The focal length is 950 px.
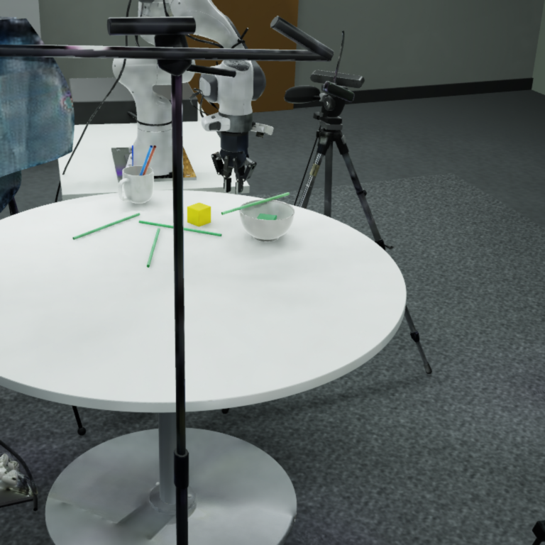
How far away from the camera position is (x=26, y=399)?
318.9 cm

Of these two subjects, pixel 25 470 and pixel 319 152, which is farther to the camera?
pixel 319 152

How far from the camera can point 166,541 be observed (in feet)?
8.450

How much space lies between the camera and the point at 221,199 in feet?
9.547

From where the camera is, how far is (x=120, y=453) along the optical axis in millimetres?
2923

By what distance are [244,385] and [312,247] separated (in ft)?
2.418

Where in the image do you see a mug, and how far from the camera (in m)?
[136,189], 2.802 m

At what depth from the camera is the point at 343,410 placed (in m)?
3.204

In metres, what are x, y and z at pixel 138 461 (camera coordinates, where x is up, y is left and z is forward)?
(-0.576, 0.409, 2.888)

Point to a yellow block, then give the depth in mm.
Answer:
(195, 211), 2691 mm

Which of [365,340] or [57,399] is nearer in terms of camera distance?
[57,399]

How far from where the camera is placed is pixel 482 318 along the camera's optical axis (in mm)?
3848

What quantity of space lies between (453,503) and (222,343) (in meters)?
1.069

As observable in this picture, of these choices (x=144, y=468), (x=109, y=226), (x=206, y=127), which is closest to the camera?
(x=206, y=127)

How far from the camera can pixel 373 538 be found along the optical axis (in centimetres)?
263.2

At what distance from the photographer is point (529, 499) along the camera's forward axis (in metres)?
2.815

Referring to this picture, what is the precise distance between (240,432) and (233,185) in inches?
31.32

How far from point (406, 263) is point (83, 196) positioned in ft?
6.024

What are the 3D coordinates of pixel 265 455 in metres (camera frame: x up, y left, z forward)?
(-0.566, 0.023, 2.941)
